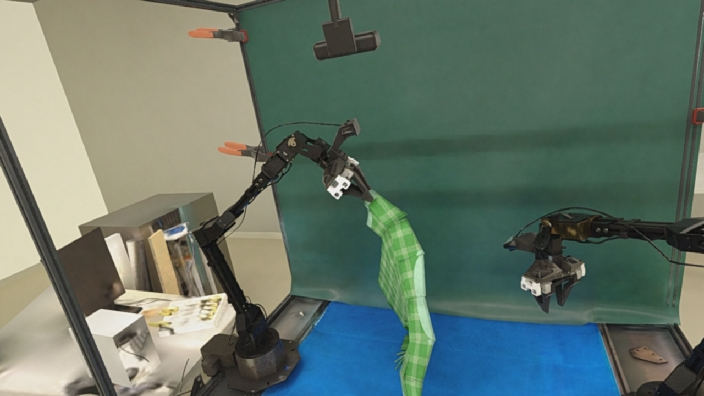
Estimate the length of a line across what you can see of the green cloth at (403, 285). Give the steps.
True size ~ 38.7 cm
Edges: (388, 201), (422, 385)
Size in pixels = sqrt((422 - 388)**2 + (385 - 201)**2) = 187 px
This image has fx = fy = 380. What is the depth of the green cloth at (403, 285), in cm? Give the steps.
Depth = focal length * true size / size in pixels = 380 * 38.7 / 187 = 78.6 cm
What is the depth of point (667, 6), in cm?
81.8
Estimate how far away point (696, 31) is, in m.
0.815
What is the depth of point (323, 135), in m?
1.220
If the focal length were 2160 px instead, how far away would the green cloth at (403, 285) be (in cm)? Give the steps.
Depth = focal length * true size / size in pixels = 2160 * 38.7 / 187 = 447.0 cm
